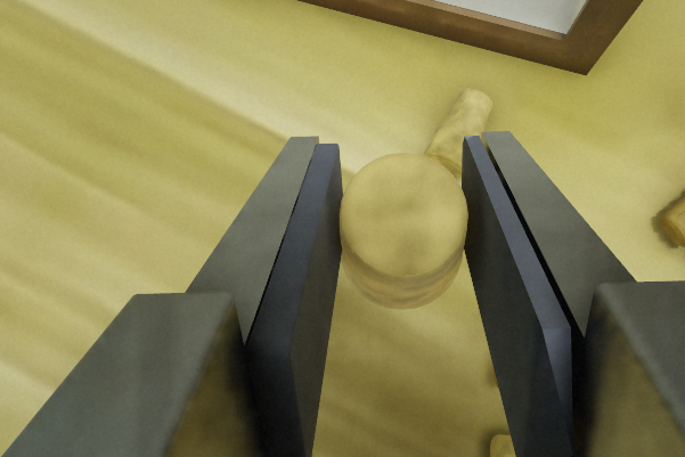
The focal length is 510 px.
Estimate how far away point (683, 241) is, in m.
0.199
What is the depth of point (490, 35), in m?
0.215
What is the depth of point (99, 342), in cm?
2.9
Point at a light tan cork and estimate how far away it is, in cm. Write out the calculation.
Location: (422, 223)
Edges: (339, 231), (466, 231)
Span in the image = 466 - 339 = 127 px
Actual span ≈ 1.5 cm
Depth = focal length · actual span / span in the image = 510 · 1.5 / 127 = 6.0 cm
